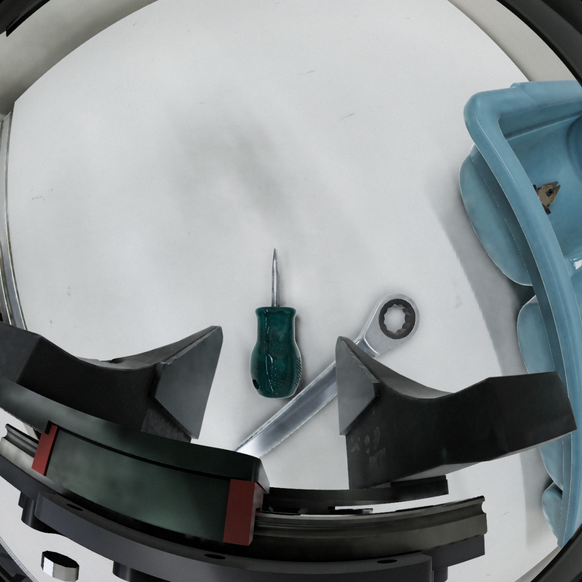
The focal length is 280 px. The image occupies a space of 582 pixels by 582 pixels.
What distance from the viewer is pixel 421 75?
0.213 m

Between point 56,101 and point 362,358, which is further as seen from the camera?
point 56,101

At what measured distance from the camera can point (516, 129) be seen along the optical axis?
146 mm

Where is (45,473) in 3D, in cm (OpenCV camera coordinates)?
(-3.2, 2.4, 2.1)

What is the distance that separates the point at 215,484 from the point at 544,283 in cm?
17.9

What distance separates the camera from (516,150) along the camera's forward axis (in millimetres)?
182

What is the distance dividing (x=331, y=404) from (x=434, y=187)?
0.195 metres

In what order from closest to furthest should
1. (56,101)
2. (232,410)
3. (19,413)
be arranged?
(19,413)
(232,410)
(56,101)

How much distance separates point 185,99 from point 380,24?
24.9cm

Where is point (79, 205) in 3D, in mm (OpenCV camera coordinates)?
(-204, -82, 210)

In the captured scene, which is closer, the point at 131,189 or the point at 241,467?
the point at 241,467

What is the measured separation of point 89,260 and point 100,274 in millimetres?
20

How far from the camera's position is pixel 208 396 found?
12.8 centimetres

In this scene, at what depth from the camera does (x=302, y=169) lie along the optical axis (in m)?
0.208

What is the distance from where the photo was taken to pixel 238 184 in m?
0.208

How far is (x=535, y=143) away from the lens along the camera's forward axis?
7.22 inches

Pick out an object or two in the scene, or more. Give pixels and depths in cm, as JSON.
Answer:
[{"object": "large silver ratchet wrench", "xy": [295, 409], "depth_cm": 19.0}, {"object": "green short screwdriver", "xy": [278, 375], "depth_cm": 16.8}]

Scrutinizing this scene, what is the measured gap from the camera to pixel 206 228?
207mm
